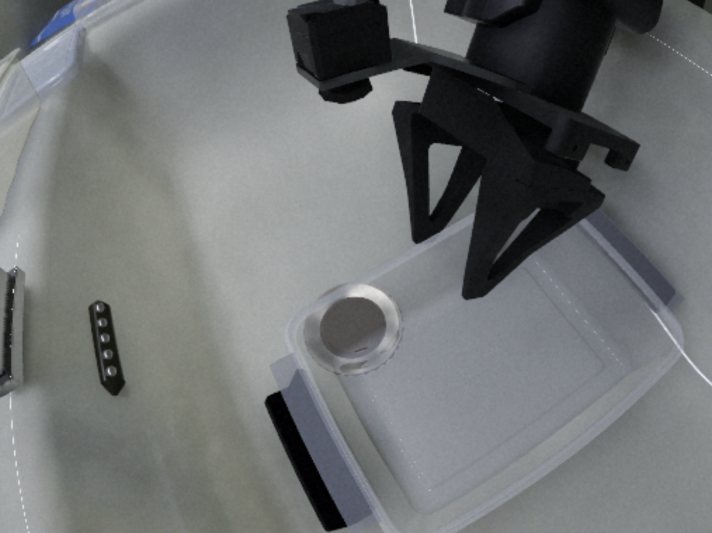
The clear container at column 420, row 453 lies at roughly twenty centimetres from the camera.
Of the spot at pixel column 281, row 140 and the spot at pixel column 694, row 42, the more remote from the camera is the spot at pixel column 281, row 140.
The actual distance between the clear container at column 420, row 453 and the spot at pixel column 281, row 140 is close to twenty-six centimetres.
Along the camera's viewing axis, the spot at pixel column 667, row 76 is sixteen centimetres out.
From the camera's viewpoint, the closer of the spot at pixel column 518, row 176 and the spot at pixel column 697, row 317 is the spot at pixel column 518, row 176.
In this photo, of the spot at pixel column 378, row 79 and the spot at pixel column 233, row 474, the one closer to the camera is the spot at pixel column 233, row 474.
